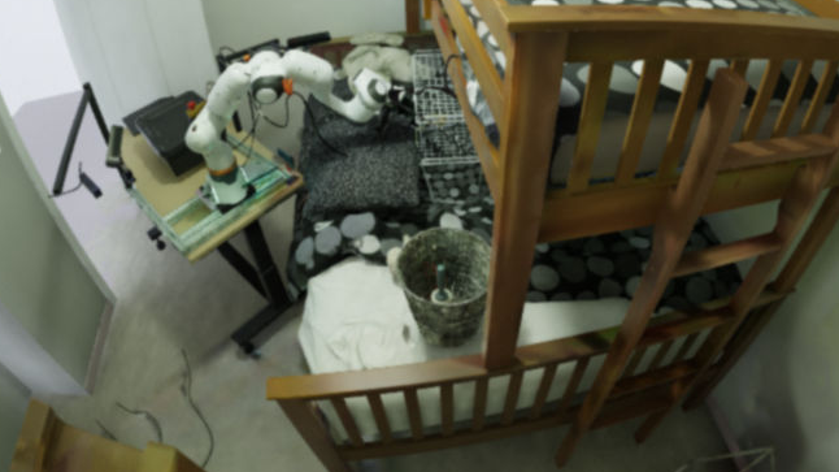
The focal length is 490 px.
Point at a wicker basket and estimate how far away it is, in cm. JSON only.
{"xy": [461, 319], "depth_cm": 127.5}
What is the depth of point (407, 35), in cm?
274.4
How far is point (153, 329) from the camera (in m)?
2.134
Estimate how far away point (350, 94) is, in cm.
249.6
